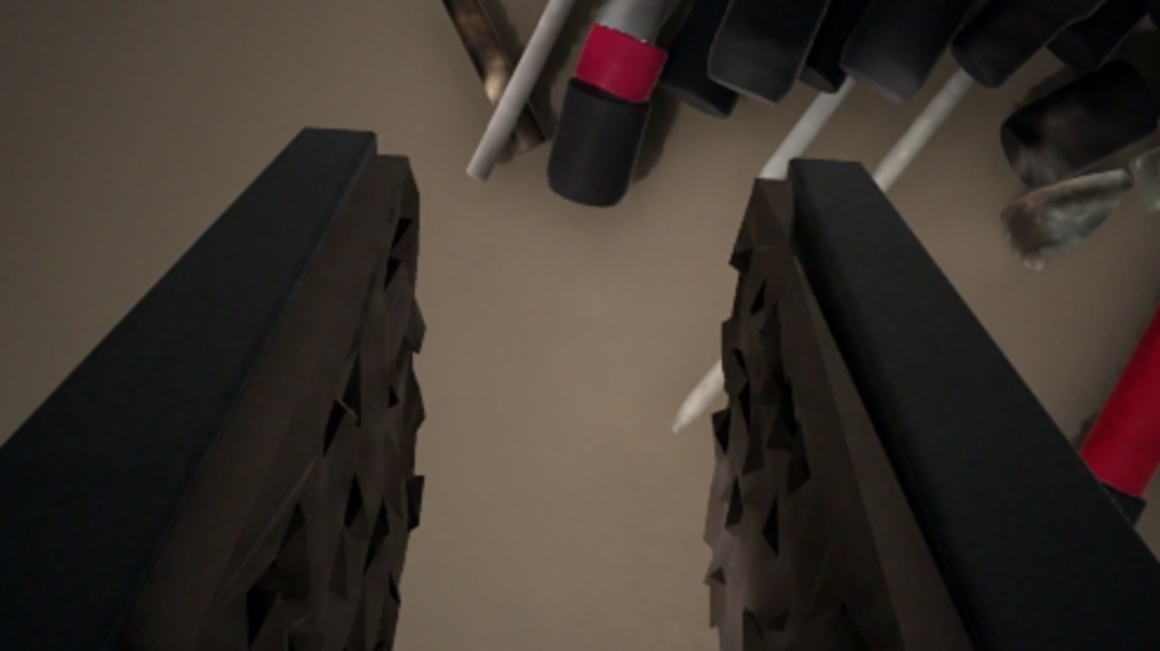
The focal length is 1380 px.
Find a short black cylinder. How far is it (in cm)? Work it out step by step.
Position in the image: (1086, 136)
Endpoints: (1059, 87), (1098, 163)
Apparent size = √((1098 - 1059)² + (163 - 87)²) = 85 px
Physical size ≈ 1.1 cm
Distance = focal length × physical size / apparent size = 1380 × 1.1 / 85 = 17.9 cm
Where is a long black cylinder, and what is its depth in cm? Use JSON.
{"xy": [1015, 19], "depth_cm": 16.2}
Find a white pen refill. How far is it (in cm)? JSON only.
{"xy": [964, 85], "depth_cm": 17.4}
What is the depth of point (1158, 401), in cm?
17.1
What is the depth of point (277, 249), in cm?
5.9
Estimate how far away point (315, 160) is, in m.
0.071
